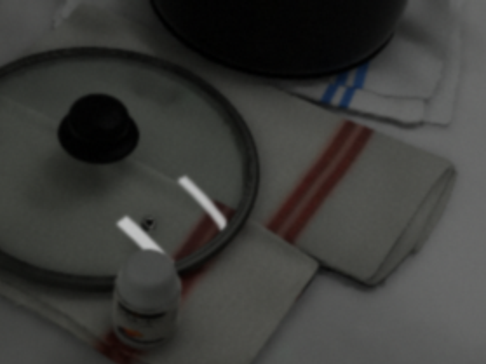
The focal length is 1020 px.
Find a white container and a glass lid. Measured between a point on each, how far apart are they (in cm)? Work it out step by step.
White container: pixel (143, 331), depth ≈ 67.1 cm
Glass lid: pixel (96, 182), depth ≈ 73.7 cm
Offset in the image plane ≈ 11.5 cm
Depth offset = 73.7 - 67.1 = 6.6 cm
Straight-line distance = √(offset in the image plane² + depth offset²) = √(11.5² + 6.6²) = 13.3 cm
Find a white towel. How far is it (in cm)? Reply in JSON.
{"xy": [432, 37], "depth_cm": 92.0}
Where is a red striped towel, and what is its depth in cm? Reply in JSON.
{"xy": [260, 291], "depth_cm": 73.1}
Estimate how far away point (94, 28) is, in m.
0.866
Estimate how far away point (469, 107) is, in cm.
88.5
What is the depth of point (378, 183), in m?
0.805
